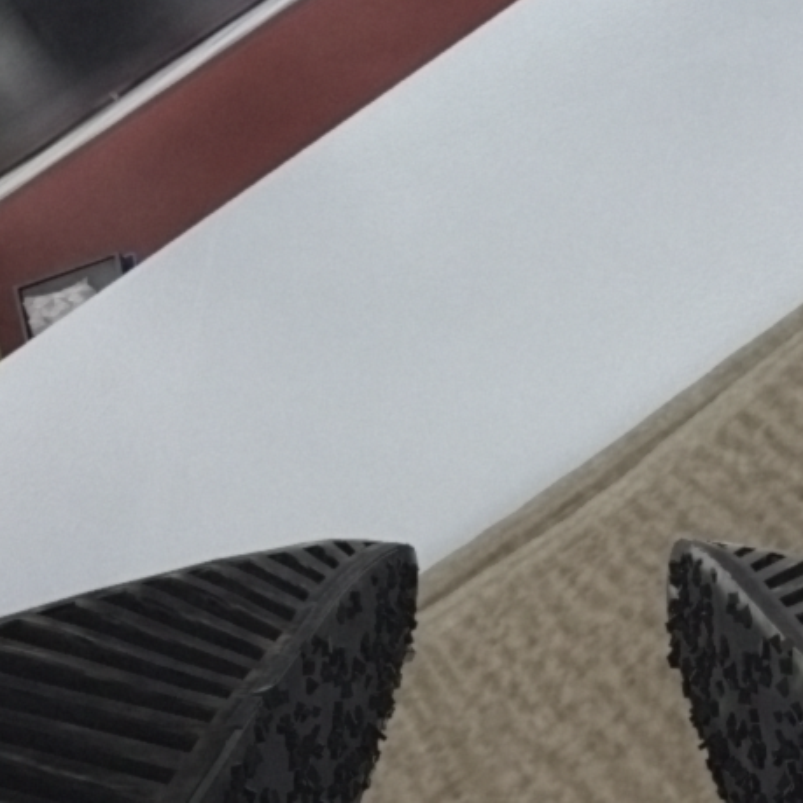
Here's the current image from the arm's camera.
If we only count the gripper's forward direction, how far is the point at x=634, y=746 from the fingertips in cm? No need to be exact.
roughly 11 cm

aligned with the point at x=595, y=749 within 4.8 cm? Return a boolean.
false

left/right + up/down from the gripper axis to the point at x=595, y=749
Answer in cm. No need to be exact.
right: 1 cm, down: 8 cm

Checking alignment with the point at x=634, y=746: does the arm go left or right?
right

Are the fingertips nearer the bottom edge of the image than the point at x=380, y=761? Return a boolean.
false

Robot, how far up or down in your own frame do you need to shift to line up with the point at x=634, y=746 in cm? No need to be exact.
down: 8 cm

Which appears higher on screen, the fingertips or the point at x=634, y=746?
the fingertips

